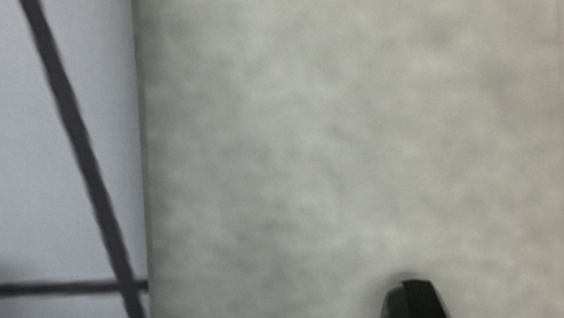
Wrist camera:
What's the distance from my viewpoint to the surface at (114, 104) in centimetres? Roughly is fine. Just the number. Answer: 12
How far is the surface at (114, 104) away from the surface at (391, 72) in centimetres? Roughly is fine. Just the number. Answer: 3
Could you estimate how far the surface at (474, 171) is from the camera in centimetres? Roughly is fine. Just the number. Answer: 12
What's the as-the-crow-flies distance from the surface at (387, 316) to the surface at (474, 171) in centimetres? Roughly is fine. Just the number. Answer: 2
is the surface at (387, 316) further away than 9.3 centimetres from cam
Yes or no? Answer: Yes.
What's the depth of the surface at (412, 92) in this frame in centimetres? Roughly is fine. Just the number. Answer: 11
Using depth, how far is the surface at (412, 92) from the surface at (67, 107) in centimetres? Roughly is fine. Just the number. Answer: 4
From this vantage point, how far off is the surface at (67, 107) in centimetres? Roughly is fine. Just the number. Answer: 12
